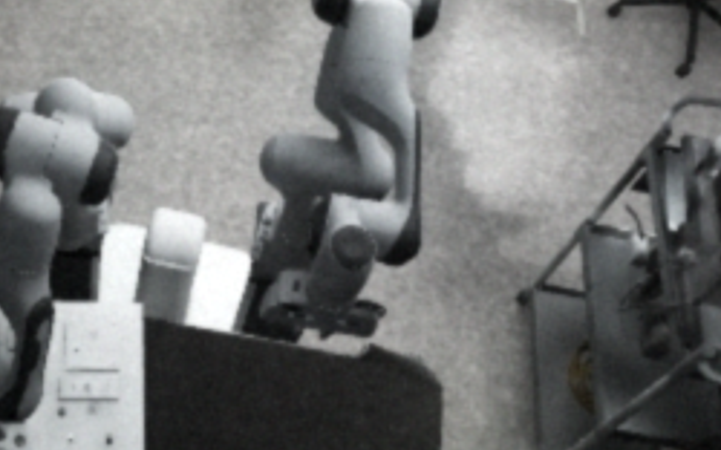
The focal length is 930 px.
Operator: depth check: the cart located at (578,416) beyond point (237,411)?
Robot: Yes
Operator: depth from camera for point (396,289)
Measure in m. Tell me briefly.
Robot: Looking through the camera, point (396,289) is about 3.08 meters away.
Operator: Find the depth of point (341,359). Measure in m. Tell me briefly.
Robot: From where the picture was taken, point (341,359) is about 1.97 meters away.
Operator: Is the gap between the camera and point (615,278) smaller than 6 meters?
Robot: Yes
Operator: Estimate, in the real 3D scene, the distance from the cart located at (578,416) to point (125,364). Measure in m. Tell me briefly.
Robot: Between the cart located at (578,416) and point (125,364), the distance is 1.55 meters.
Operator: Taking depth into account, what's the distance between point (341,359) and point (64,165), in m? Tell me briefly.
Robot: The distance of point (341,359) from point (64,165) is about 0.83 meters.
